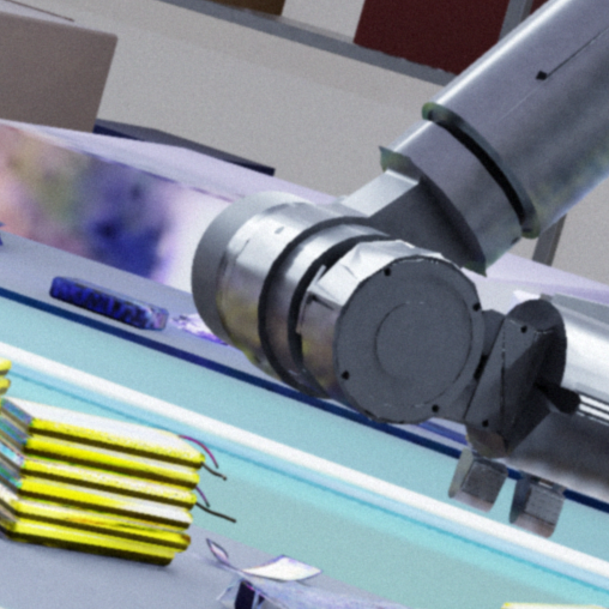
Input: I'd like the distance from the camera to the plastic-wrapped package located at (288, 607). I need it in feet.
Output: 6.7
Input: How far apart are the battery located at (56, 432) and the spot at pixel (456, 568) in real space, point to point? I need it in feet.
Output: 1.5
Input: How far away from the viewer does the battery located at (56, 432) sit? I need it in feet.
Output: 7.0
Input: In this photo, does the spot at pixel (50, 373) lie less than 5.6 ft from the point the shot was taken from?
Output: No
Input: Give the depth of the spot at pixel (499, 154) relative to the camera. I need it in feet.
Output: 5.3
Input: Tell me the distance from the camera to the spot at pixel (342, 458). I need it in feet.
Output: 9.4
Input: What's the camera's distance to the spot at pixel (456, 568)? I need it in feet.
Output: 8.2
